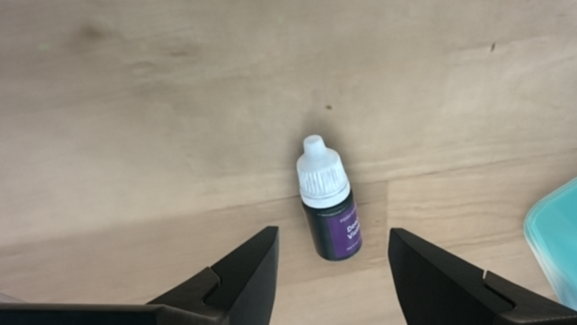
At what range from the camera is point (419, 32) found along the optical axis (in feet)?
0.35

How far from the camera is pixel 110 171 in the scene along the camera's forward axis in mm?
119

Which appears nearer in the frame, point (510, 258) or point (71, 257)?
point (71, 257)

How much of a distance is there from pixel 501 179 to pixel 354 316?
94mm

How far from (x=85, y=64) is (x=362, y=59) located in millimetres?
81

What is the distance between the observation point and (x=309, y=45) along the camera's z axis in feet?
0.35

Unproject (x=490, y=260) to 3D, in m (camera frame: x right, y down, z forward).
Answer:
(0.098, 0.047, 0.165)

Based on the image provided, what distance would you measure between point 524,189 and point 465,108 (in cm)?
5.3

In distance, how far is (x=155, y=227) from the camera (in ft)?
0.43

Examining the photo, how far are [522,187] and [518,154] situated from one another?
0.02 meters

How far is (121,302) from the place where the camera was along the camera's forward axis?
0.15 meters

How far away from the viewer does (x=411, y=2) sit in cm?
10.4

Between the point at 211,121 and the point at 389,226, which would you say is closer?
the point at 211,121

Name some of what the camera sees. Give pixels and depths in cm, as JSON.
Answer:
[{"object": "purple-labeled food color bottle", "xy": [332, 224], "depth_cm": 11.7}]

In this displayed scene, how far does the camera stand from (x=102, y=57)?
4.01 inches

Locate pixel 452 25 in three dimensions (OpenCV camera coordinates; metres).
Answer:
(0.052, -0.043, 0.108)

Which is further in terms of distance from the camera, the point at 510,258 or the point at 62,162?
the point at 510,258

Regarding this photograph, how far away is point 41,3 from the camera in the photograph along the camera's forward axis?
9.4cm
